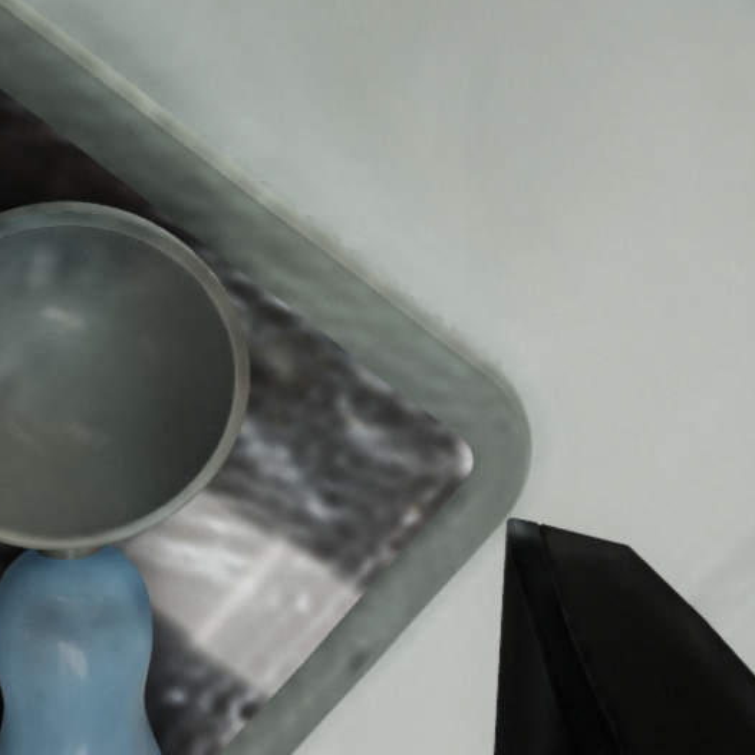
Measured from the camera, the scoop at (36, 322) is 17.7 cm away.
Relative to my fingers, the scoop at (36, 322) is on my left.
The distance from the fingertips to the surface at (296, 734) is 6.3 cm.
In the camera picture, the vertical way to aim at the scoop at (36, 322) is up.
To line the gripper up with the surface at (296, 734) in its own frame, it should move 0.9 cm to the right and 4.2 cm down.
